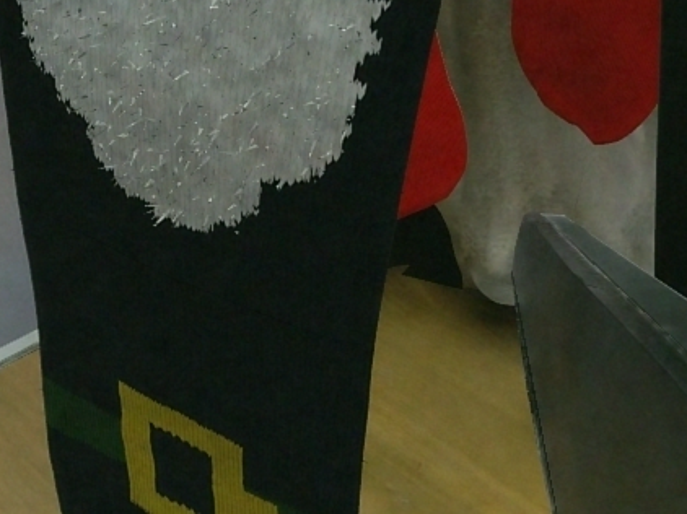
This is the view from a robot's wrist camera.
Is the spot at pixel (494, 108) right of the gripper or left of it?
Right

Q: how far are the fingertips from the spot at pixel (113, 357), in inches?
3.0 in

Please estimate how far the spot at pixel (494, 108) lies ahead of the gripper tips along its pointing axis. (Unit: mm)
239 mm

